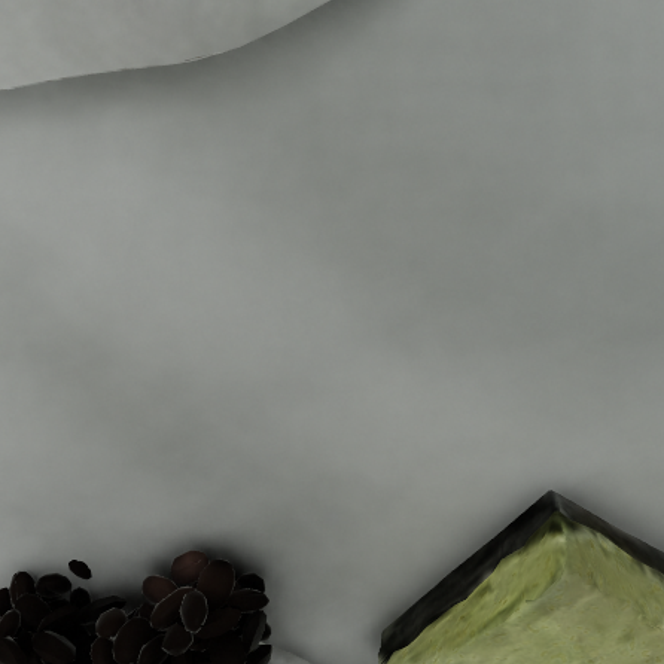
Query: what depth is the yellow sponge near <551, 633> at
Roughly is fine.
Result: Roughly 10 inches
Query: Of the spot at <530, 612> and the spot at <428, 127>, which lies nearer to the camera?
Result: The spot at <428, 127>
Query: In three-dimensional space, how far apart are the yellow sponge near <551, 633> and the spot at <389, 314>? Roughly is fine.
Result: Roughly 3 inches
